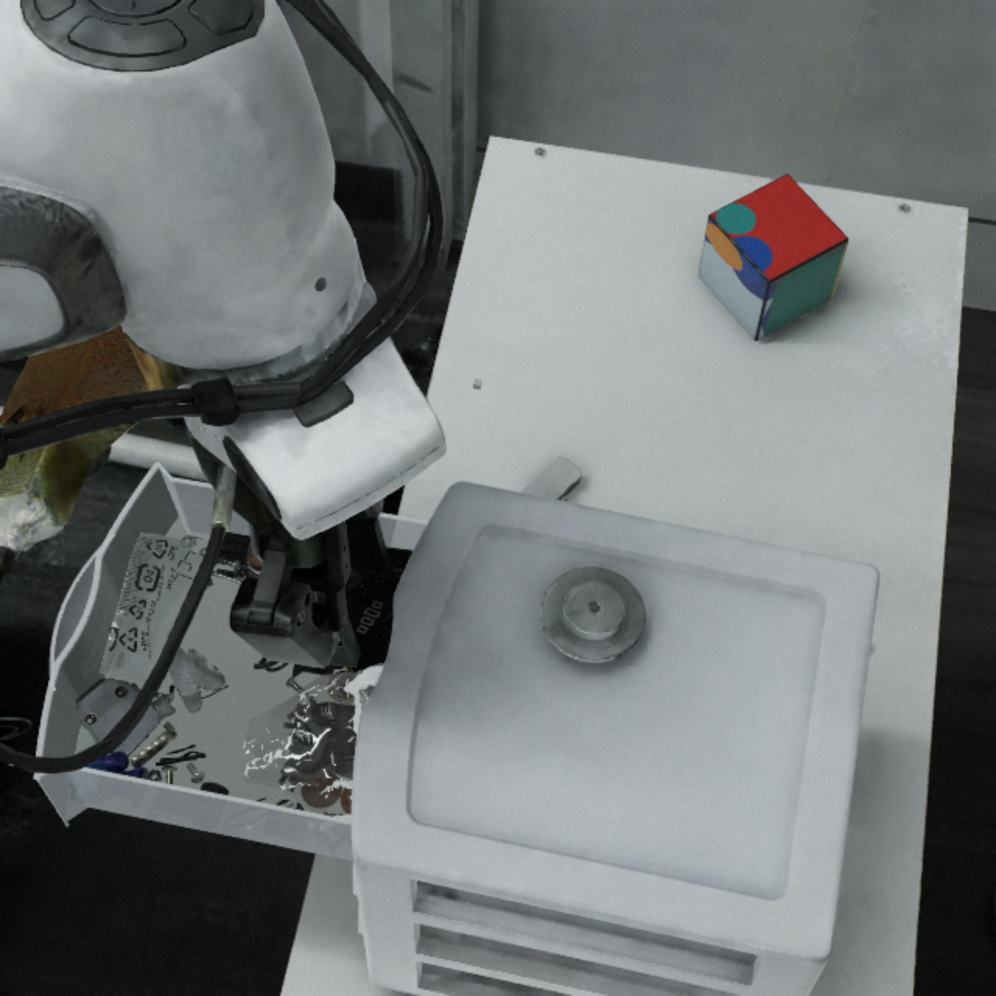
the multicoloured cube at (794, 249) or the metal pulley at (607, 629) farther away - The multicoloured cube
breadth of the metal pulley at (607, 629) - 0.04 m
